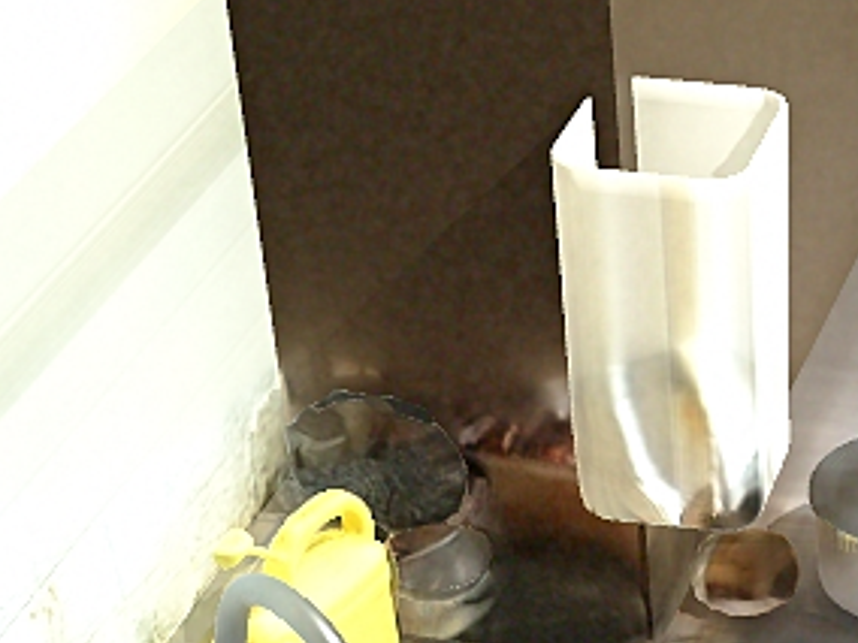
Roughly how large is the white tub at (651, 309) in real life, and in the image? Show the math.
Real size ≈ 32.3 cm
Edges: (669, 82), (669, 524)
Size in the image = 524 − 82 = 442 px
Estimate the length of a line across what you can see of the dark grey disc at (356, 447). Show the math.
Real size ≈ 14.5 cm
Edges: (293, 418), (464, 496)
Size in the image = √((464 − 293)² + (496 − 418)²) = 188 px
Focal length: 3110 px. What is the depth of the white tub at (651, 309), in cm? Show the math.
Depth = focal length × real size / size in the image = 3110 × 32.3 / 442 = 227.3 cm
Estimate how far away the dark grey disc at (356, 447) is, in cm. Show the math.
Depth = focal length × real size / size in the image = 3110 × 14.5 / 188 = 239.9 cm
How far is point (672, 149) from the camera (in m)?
2.284
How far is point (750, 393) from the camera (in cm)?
223.6
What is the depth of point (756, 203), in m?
2.167
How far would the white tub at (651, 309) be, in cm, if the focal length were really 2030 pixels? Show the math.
Depth = focal length × real size / size in the image = 2030 × 32.3 / 442 = 148.3 cm
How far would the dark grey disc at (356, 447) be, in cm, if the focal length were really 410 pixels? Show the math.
Depth = focal length × real size / size in the image = 410 × 14.5 / 188 = 31.6 cm
